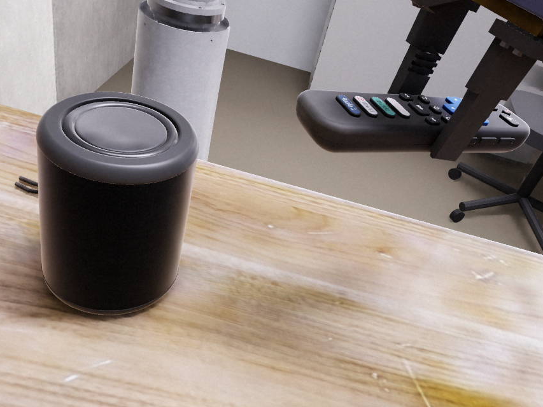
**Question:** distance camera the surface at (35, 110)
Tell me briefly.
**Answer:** That's 1806 millimetres.

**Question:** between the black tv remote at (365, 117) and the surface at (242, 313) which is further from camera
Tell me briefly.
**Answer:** The farther one is the surface at (242, 313).

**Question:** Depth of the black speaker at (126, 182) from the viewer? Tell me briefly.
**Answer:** About 234 millimetres from the camera.

